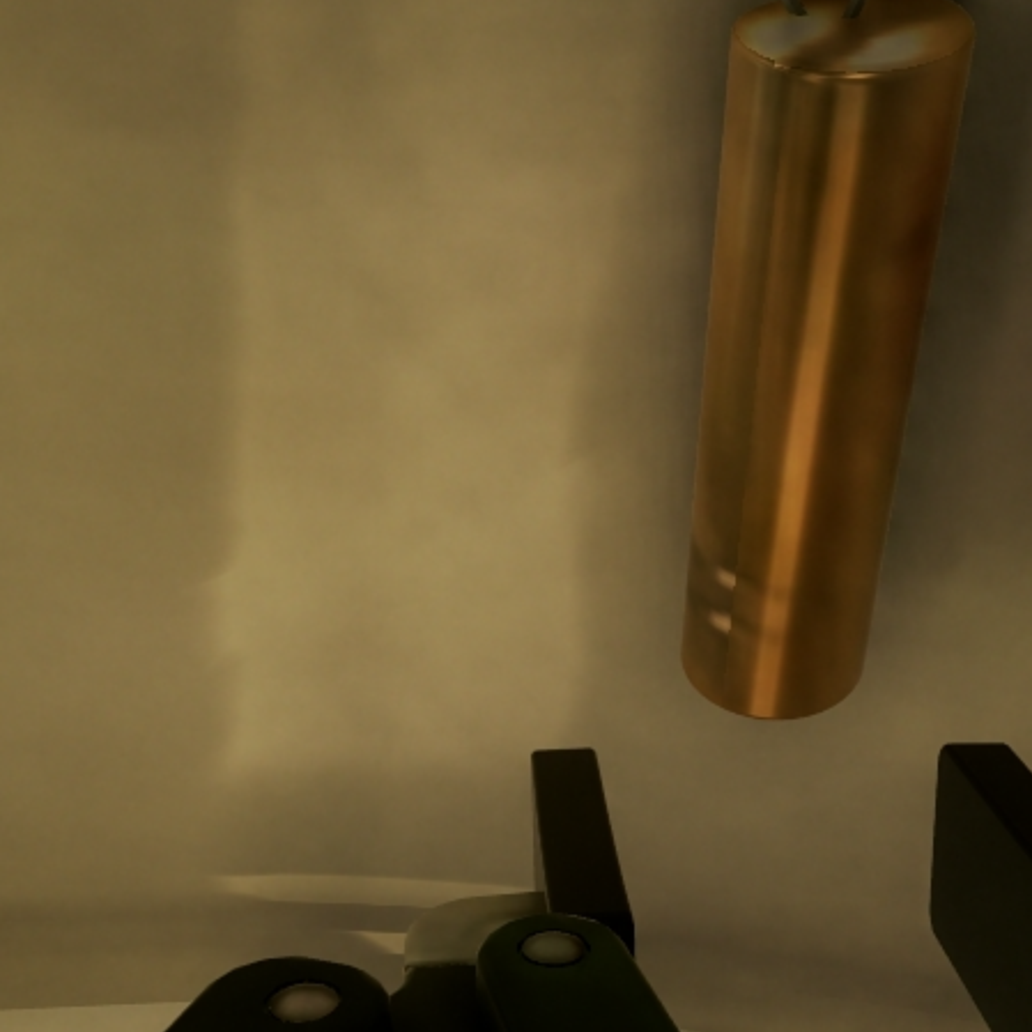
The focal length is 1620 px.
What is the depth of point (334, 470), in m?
0.20
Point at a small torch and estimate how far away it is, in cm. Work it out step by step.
Position in the image: (867, 203)
Edges: (707, 311), (919, 348)
Size in the image = √((919 - 707)² + (348 - 311)²) = 215 px
True size ≈ 2.2 cm
Distance = focal length · true size / size in the image = 1620 · 2.2 / 215 = 16.6 cm
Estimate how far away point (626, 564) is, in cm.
21.3
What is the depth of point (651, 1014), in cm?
11.1
